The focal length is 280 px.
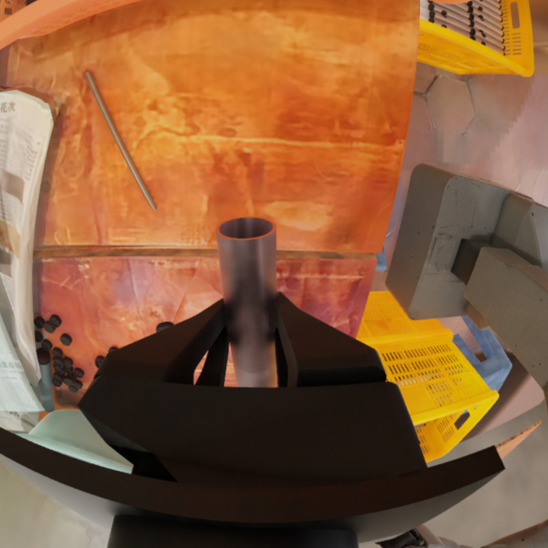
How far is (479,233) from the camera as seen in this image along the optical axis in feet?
2.444

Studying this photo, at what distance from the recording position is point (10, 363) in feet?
0.699

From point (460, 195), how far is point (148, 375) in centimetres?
86.9

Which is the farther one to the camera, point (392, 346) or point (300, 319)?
point (392, 346)

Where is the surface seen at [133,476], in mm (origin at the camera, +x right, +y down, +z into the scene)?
(-23, 33, 34)

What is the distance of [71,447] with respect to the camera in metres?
0.234

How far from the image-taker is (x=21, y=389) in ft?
0.766

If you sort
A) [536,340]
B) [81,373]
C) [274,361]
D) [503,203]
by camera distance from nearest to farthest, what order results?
[274,361] < [81,373] < [536,340] < [503,203]

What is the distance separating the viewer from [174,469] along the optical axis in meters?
0.038

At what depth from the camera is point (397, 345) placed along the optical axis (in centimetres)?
83.5

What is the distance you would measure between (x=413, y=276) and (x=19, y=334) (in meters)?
0.954

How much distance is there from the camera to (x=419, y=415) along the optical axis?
22.81 inches

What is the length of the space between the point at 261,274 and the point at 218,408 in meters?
0.059

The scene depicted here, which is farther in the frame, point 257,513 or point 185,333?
point 185,333

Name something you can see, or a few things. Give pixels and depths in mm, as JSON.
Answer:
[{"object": "grey metal cylinder", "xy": [241, 293], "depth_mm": 106}, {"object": "yellow crate", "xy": [471, 65], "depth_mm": 561}]

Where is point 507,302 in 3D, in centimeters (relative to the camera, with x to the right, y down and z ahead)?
(59.2, 7.5, 54.5)

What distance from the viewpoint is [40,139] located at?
0.142m
